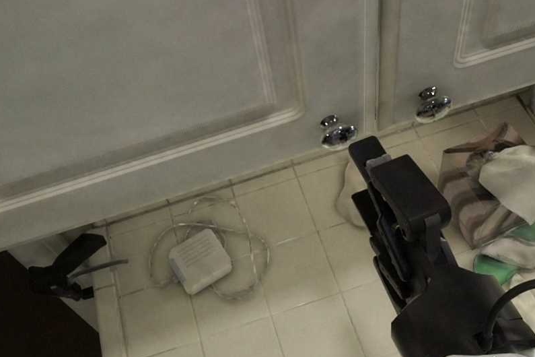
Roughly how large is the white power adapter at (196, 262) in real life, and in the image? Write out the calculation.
Real size ≈ 8.1 cm
Edge pixels: (177, 275), (222, 247)
Apparent size = √((222 - 177)² + (275 - 247)²) = 53 px
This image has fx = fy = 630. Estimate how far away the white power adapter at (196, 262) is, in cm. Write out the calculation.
Distance = focal length · real size / apparent size = 630 · 8.1 / 53 = 96.3 cm
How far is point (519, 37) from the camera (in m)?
0.488
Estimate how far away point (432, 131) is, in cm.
108.7
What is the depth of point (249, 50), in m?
0.409
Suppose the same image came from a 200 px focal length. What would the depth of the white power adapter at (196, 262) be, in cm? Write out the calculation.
Distance = focal length · real size / apparent size = 200 · 8.1 / 53 = 30.6 cm
